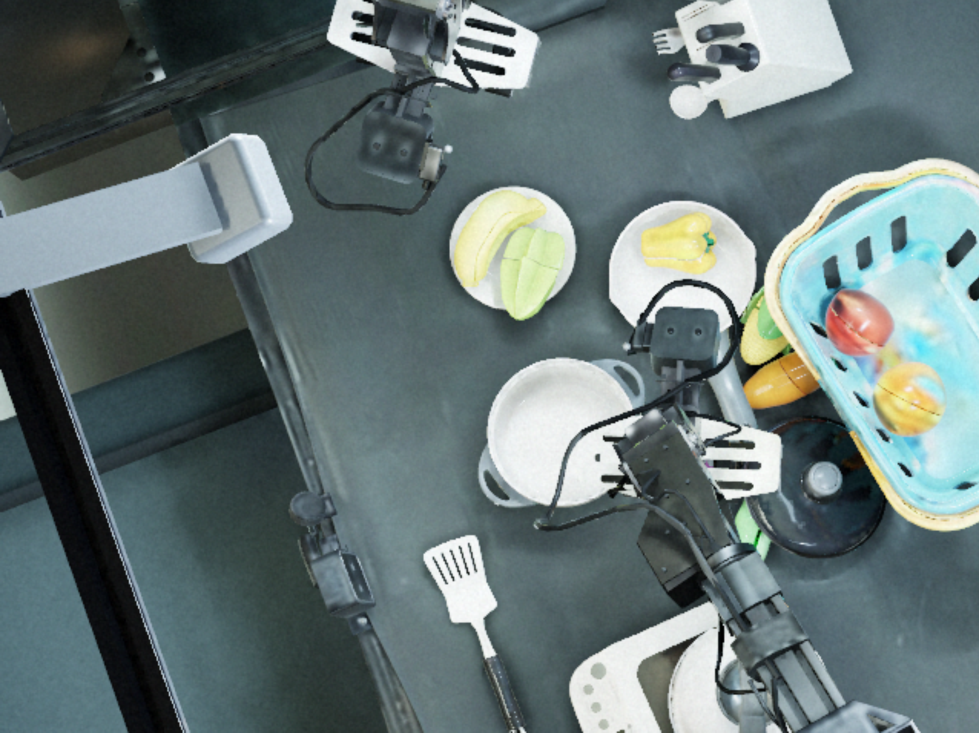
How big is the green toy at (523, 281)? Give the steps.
Real size: about 4.7 cm
Opposite edges: (510, 314), (533, 260)
Apparent size = sqrt((533 - 510)^2 + (314 - 260)^2) = 59 px
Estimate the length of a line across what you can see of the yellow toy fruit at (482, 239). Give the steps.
Real size: about 8.0 cm
Opposite edges: (455, 270), (523, 196)
Apparent size = sqrt((523 - 455)^2 + (270 - 196)^2) = 100 px
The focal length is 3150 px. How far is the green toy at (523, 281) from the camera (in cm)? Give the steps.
Depth = focal length * real size / apparent size = 3150 * 4.7 / 59 = 250.9 cm
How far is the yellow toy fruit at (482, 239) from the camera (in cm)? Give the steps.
Depth = focal length * real size / apparent size = 3150 * 8.0 / 100 = 252.0 cm
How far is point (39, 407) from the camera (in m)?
1.219
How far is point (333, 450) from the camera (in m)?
2.512
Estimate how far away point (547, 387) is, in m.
2.514
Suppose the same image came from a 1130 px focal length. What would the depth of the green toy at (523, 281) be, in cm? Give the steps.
Depth = focal length * real size / apparent size = 1130 * 4.7 / 59 = 90.0 cm
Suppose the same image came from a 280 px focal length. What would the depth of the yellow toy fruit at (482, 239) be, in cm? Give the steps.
Depth = focal length * real size / apparent size = 280 * 8.0 / 100 = 22.4 cm
